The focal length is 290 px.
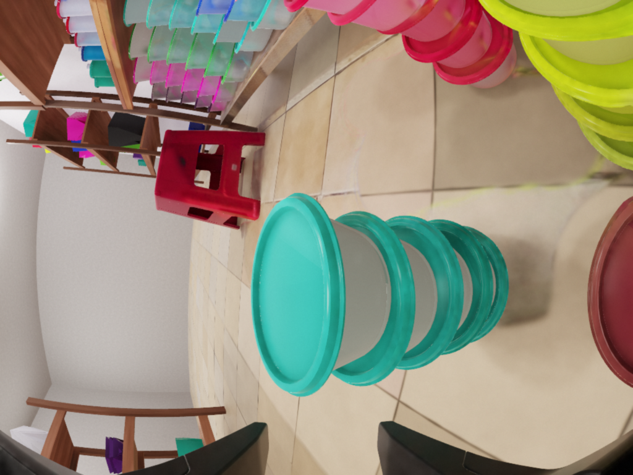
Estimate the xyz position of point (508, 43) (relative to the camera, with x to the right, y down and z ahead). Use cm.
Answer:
(23.5, -23.7, 24.0)

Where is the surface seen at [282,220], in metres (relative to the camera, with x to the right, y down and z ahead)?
(-0.026, -0.013, 0.219)

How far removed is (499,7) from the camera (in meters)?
0.10

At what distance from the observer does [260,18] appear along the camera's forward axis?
489 millimetres

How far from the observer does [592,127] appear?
0.14 m

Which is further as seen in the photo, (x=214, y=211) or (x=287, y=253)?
(x=214, y=211)

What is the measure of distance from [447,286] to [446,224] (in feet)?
0.28

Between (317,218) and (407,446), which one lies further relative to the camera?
(317,218)

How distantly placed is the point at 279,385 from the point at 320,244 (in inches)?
4.41

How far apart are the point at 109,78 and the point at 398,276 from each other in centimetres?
130.5

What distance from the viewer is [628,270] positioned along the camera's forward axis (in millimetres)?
110

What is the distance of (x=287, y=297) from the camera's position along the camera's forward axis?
20.1 centimetres

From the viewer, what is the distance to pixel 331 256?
148 mm

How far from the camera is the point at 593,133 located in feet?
0.56

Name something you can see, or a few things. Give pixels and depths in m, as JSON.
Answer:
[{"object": "red plastic stool", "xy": [214, 199], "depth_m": 1.119}, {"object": "red lidded tub", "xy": [424, 28], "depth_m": 0.253}]

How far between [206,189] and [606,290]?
3.952 ft

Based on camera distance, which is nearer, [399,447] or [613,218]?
[399,447]

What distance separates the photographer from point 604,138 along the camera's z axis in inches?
6.38
